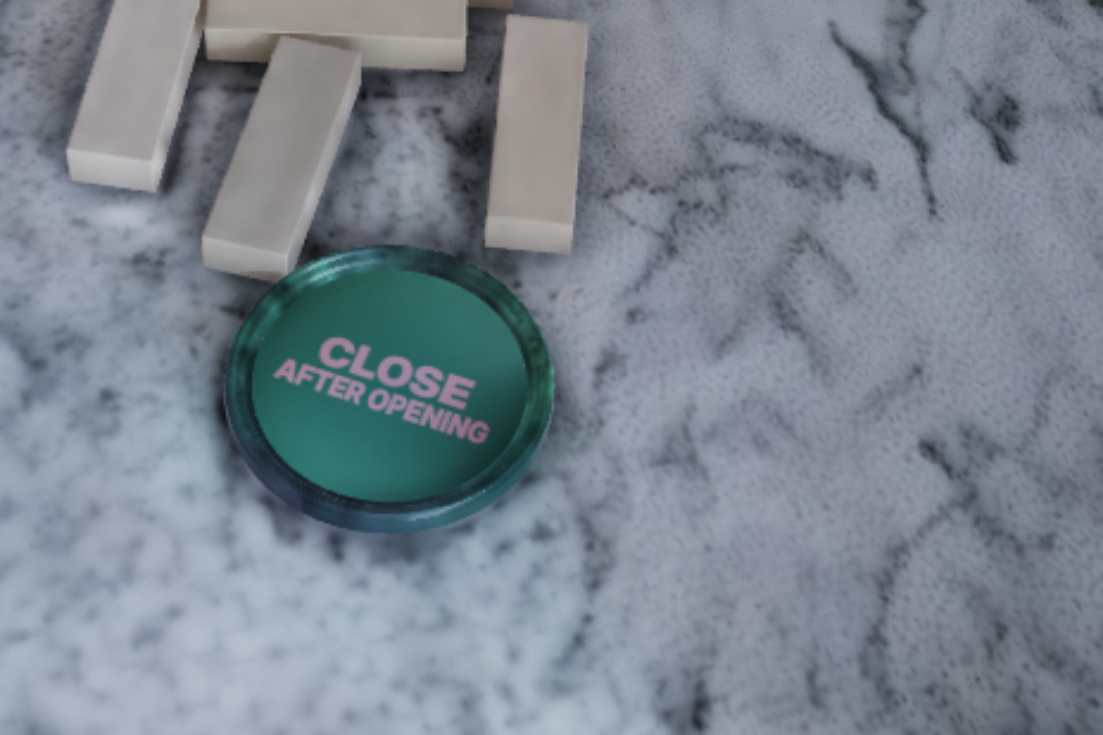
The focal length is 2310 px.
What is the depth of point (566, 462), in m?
0.610
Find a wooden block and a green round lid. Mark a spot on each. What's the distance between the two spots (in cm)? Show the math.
Wooden block: at (547, 74), depth ~ 66.8 cm
Green round lid: at (438, 405), depth ~ 61.1 cm
Gap across the image ~ 9.5 cm
Depth gap = 66.8 - 61.1 = 5.7 cm
Straight-line distance = sqrt(gap across the image**2 + depth gap**2) = sqrt(9.5**2 + 5.7**2) = 11.1 cm
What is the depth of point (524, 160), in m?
0.649
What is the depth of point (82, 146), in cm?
63.5
